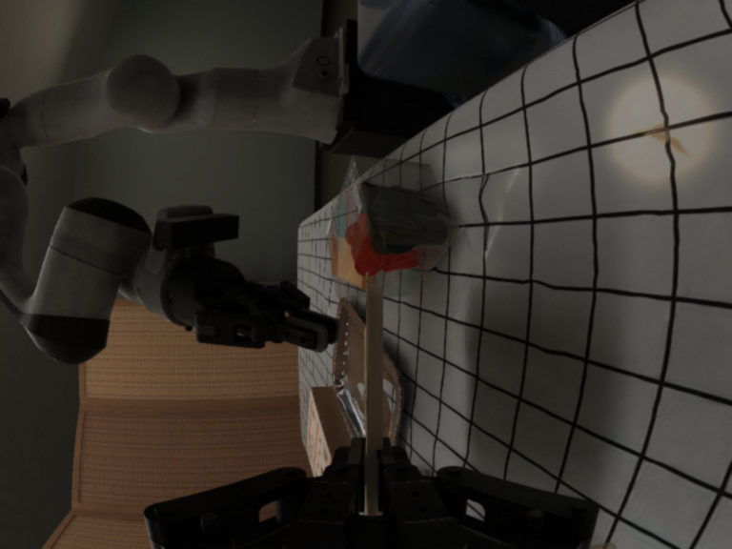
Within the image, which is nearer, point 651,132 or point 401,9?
point 651,132

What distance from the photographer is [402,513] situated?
0.075 meters

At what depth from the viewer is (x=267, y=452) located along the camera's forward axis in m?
1.320

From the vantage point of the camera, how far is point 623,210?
0.138 m

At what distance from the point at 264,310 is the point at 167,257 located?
0.404 feet

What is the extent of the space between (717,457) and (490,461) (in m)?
0.168

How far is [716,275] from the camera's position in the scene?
0.303 ft

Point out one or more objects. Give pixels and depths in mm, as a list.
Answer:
- clear plastic container (422, 208): 270 mm
- beige box lid (376, 334): 142 mm

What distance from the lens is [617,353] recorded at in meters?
0.141

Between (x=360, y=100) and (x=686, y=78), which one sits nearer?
(x=686, y=78)

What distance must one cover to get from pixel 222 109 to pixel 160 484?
4.535ft

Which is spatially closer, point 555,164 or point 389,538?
point 389,538

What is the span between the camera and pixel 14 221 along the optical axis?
300 millimetres

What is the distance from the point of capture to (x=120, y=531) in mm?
823

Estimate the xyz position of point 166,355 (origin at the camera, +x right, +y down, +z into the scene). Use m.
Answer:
(-0.894, 0.361, 1.389)

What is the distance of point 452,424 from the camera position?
0.277 meters

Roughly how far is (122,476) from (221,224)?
139.9cm

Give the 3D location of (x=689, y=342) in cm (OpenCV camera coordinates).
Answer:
(13.6, 2.9, 10.3)
